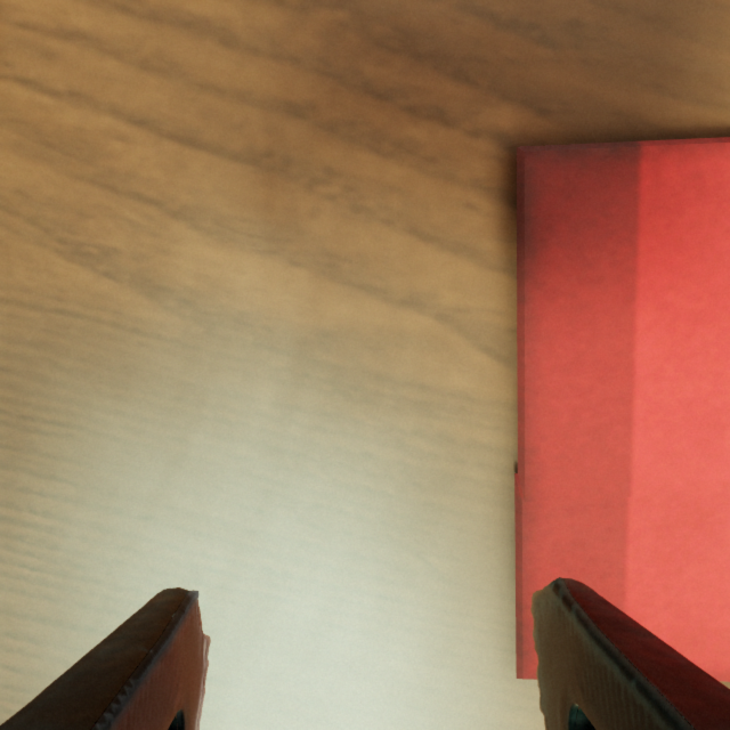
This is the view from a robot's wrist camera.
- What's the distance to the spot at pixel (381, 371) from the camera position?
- 16.3 centimetres
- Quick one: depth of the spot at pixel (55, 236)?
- 15.6 centimetres
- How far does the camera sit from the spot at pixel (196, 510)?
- 16.8 centimetres
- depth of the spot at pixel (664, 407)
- 16.0 centimetres
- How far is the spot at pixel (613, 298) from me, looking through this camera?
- 15.5 centimetres
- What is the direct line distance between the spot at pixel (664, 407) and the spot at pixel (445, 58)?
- 8.7 centimetres
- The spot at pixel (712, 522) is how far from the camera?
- 16.5 centimetres
